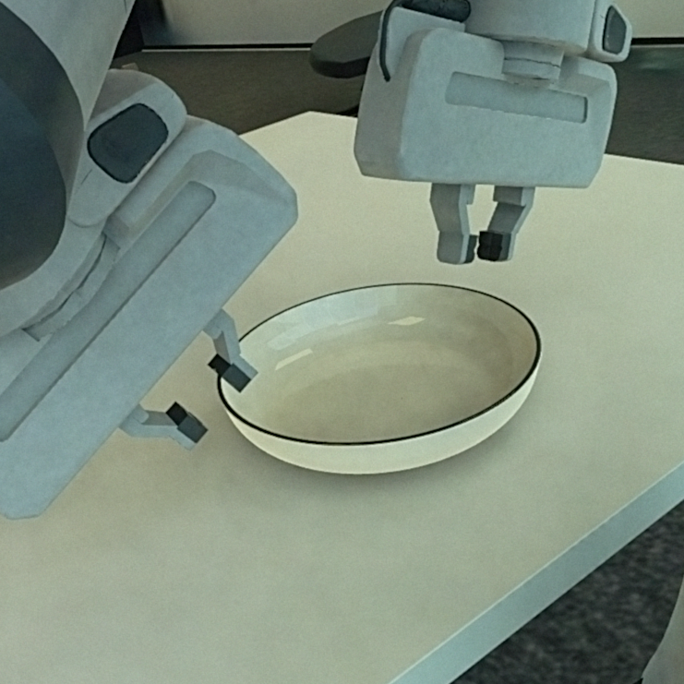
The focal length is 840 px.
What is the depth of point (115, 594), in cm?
39.3
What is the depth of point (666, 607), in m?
1.284
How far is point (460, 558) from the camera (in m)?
0.375
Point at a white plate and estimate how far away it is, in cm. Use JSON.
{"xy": [387, 346], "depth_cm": 53.7}
